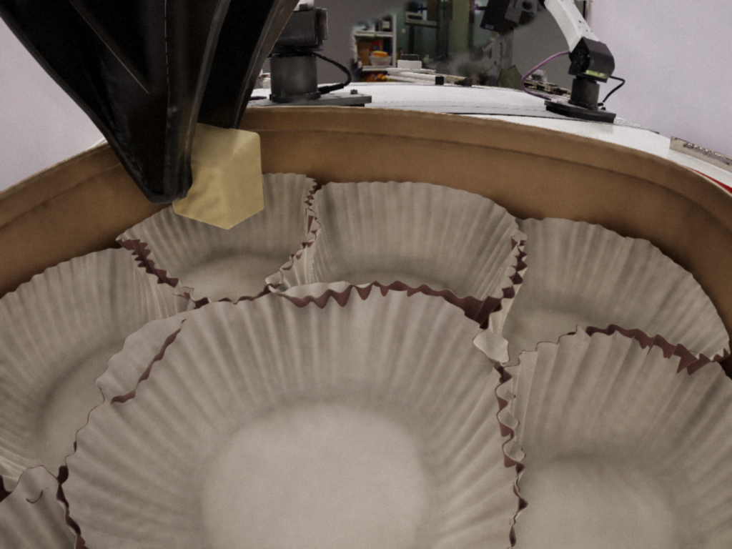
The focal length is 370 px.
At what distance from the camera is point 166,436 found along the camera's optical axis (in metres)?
0.064

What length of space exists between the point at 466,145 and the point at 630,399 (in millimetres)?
86

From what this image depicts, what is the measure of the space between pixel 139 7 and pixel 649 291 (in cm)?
15.9

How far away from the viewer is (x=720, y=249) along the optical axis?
0.068m

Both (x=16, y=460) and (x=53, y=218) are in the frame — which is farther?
(x=53, y=218)

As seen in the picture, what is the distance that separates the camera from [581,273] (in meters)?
0.112

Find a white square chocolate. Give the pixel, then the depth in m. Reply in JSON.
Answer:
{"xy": [224, 166], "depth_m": 0.088}

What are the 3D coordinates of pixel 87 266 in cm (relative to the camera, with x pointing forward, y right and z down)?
(9.6, -8.9, -0.3)

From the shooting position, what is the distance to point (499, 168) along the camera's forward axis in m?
0.109

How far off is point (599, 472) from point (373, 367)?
0.061 metres

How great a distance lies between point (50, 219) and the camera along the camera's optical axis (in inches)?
3.18

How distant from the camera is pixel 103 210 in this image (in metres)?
0.100

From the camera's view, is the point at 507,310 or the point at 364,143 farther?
the point at 364,143

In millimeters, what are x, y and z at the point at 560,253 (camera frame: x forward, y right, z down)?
(114, 66, -7)

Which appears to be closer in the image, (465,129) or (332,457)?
(332,457)

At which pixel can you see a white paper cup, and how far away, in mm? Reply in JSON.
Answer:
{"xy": [433, 260], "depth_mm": 132}

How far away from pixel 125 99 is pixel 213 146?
0.028 m

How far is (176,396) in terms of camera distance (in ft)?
0.224

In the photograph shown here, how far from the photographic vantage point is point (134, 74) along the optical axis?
0.209 ft
